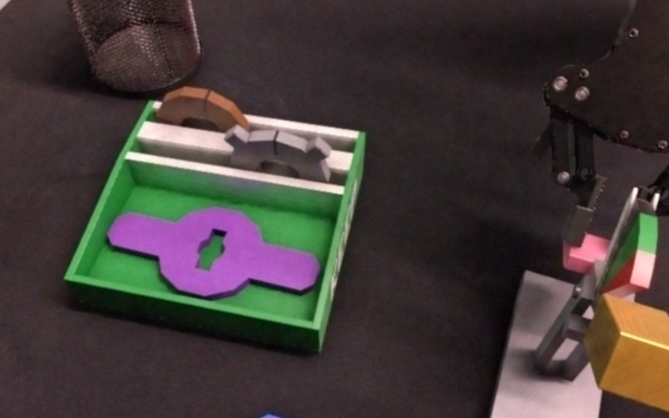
**Question:** Tell me how far into the scene the flat rotor at (290, 153) sits, measured from the camera. (in inches) Tell me briefly.
**Answer:** 13.4 in.

**Question:** Distance of the grey stand at (538, 369) from camera < 6.7 in? (yes/no)
**Answer:** No.

**Question:** Check which of the black mesh pen holder at (159, 70) and the purple plate at (184, 252) is farther from the camera. Tell me briefly.
**Answer:** Looks like the black mesh pen holder.

**Question:** I want to know how far the brown disc at (184, 101) is from the camera. (in inches) Tell me briefly.
**Answer:** 14.3 in, roughly.

**Question:** Let me know the depth of the point at (39, 377). (in inches) Answer in a sentence.
**Answer:** I'd estimate 12.6 in.

**Question:** The point at (459, 305) is how far from the camera? (in inches) Answer in a sentence.
**Answer:** I'd estimate 13.7 in.

**Question:** Can you tell how far the point at (265, 391) is from the camera? (in inches) Tell me briefly.
**Answer:** 12.5 in or so.

